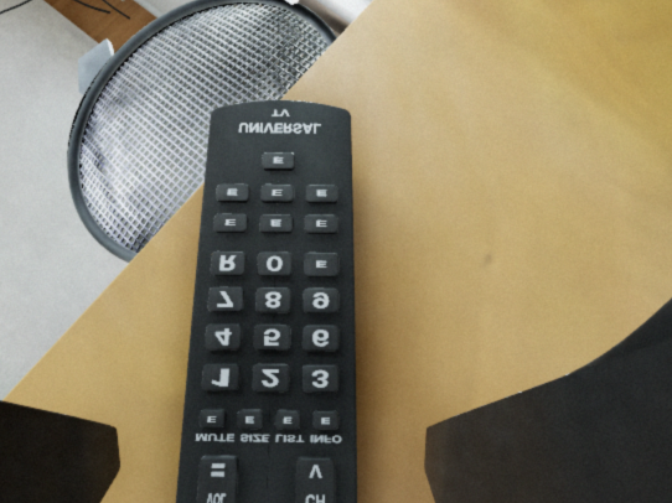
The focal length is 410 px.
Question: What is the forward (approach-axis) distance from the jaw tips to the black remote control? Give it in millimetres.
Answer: 32

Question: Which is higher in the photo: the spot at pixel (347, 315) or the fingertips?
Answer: the spot at pixel (347, 315)

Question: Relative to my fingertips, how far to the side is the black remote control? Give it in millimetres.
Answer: 5 right

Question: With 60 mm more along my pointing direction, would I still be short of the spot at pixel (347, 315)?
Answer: no

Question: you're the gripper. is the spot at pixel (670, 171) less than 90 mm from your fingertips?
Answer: no

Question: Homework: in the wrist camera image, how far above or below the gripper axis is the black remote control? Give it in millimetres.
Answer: 33 up

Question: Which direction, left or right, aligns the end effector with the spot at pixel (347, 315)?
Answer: right

